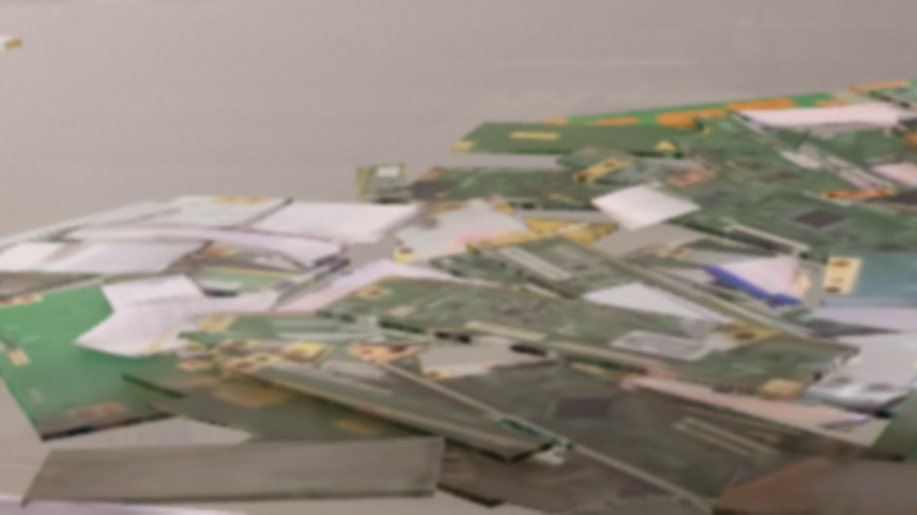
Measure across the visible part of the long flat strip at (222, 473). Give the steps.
Actual span ~ 10.5 cm
Edges: (34, 480), (438, 466)
Span in pixels = sqrt((438 - 34)**2 + (480 - 466)**2) = 404 px
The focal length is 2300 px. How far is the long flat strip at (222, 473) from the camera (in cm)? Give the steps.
Distance = focal length * actual span / span in pixels = 2300 * 10.5 / 404 = 59.8 cm
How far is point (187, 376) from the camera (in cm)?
65.7
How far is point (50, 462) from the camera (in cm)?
60.1
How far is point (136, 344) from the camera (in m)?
0.69
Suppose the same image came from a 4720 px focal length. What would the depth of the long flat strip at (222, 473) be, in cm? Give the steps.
Distance = focal length * actual span / span in pixels = 4720 * 10.5 / 404 = 122.7 cm
